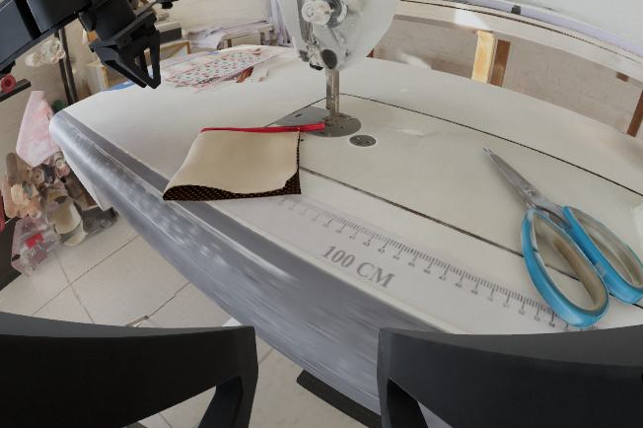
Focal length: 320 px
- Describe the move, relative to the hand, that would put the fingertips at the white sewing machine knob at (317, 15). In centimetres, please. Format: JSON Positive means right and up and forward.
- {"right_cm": -0.7, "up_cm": 16.1, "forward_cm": 13.1}
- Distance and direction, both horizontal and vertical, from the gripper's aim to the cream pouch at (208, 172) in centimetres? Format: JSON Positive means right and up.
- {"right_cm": -9.3, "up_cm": 5.4}
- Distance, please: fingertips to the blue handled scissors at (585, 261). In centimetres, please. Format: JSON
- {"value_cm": 18.3}
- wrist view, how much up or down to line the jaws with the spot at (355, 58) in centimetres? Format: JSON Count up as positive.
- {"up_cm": 15.9}
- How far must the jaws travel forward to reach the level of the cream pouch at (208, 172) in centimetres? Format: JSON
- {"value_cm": 16.9}
